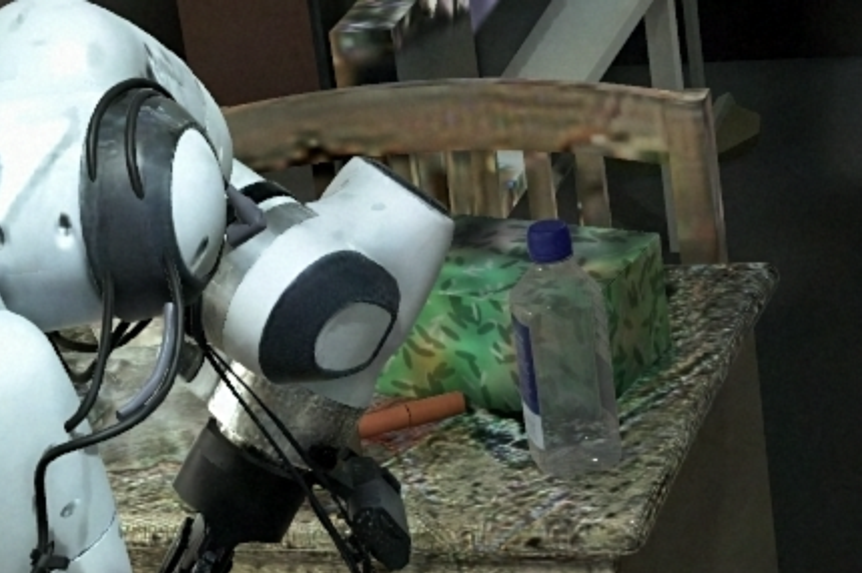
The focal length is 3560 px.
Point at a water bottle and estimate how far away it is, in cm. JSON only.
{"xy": [546, 365], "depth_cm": 249.4}
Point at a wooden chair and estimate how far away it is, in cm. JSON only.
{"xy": [480, 109], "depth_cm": 308.7}
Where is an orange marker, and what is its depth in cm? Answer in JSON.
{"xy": [373, 425], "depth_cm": 263.7}
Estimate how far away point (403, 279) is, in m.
2.07
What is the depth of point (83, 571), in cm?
161.9
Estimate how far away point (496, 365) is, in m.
2.65
